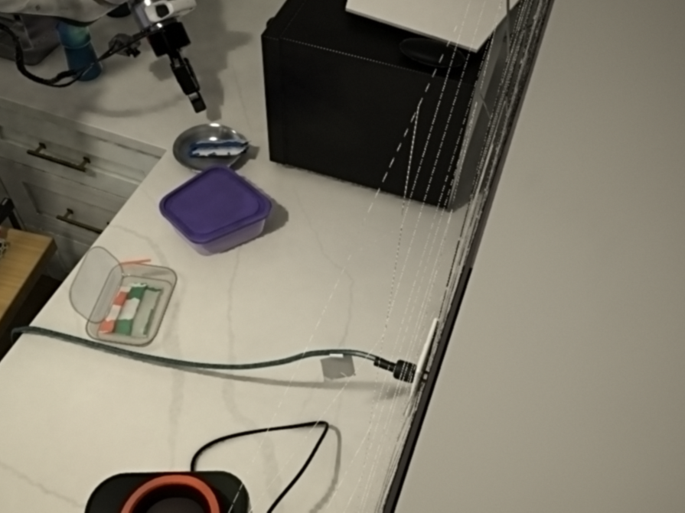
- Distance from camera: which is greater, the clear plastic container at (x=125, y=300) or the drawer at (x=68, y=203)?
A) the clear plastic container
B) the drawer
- B
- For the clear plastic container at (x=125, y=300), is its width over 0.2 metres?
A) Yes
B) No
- B
